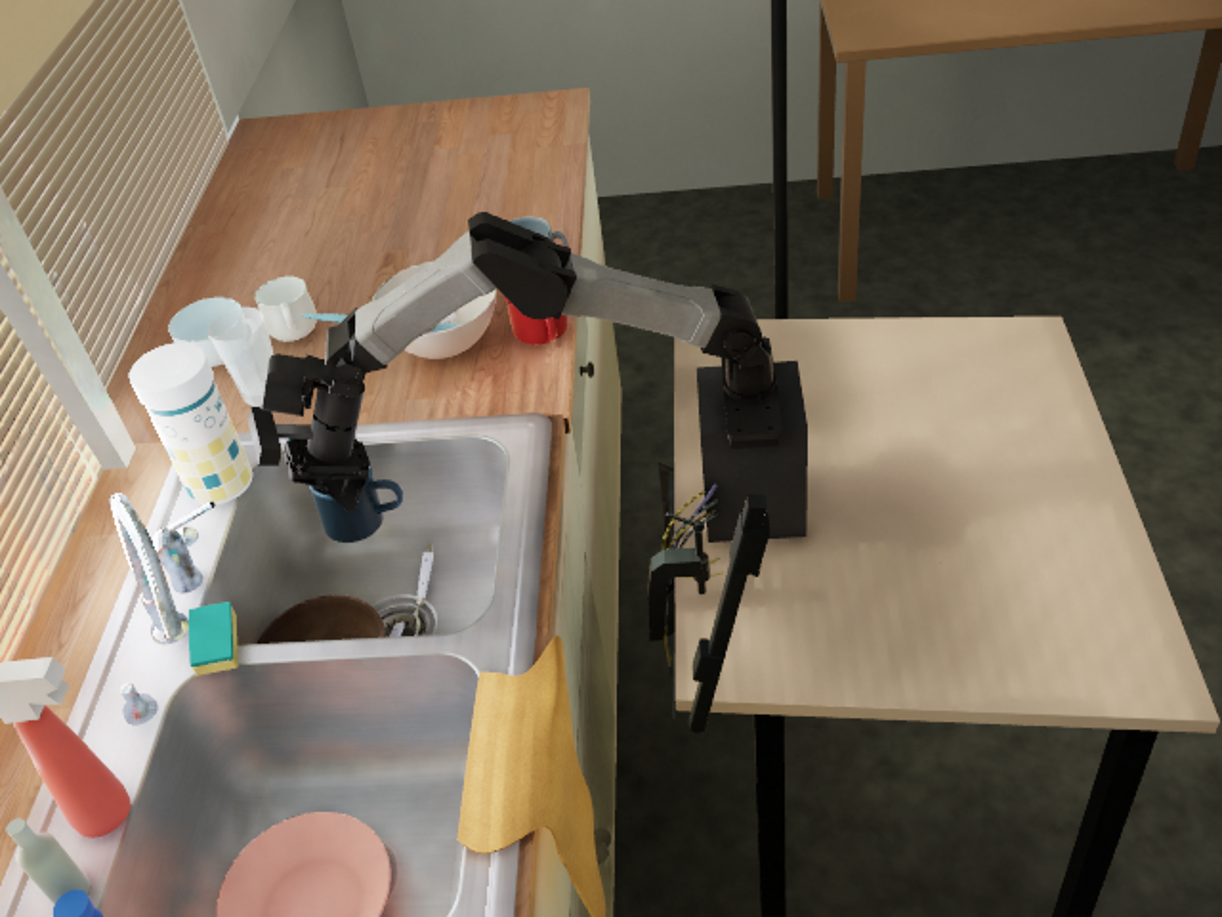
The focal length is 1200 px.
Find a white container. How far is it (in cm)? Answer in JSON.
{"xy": [205, 465], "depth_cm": 161.6}
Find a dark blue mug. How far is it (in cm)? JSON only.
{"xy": [333, 524], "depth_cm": 166.0}
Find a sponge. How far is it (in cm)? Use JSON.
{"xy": [218, 619], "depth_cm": 148.1}
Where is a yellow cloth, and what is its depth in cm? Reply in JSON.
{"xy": [516, 726], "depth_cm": 134.0}
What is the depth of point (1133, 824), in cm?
216.7
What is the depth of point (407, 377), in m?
1.848
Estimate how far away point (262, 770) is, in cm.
156.4
